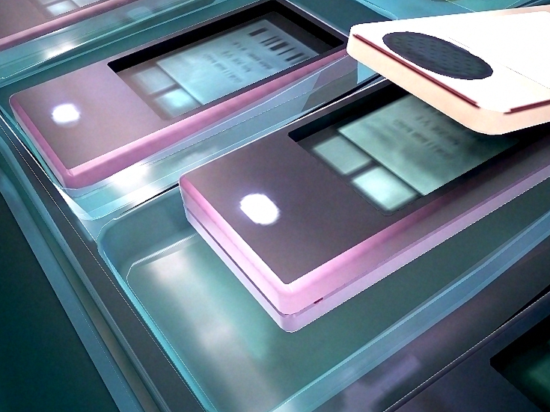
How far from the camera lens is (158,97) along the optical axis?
0.715 ft

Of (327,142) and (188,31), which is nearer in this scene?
(327,142)

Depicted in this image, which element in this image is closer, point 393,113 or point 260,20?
point 393,113

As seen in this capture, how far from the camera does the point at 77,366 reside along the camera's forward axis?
6.38 inches

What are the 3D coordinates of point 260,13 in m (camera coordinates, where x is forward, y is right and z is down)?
(0.252, -0.005, -0.072)

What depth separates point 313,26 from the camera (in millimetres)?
237

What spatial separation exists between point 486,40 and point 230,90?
8.0 centimetres

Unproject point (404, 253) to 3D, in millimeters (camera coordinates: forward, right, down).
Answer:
(169, 32, 12)

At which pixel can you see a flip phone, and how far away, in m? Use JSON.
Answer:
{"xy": [472, 69], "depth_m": 0.165}

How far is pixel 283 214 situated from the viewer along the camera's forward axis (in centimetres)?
16.7

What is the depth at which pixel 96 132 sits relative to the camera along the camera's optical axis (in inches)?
7.81

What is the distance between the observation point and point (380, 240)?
6.29 inches

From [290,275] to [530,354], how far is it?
0.053 meters

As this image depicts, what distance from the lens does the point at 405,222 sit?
16.3 cm

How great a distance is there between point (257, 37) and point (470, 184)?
105 millimetres

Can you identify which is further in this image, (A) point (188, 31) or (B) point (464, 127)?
(A) point (188, 31)

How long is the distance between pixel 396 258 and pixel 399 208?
1.3 cm

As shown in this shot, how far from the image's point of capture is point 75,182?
188mm
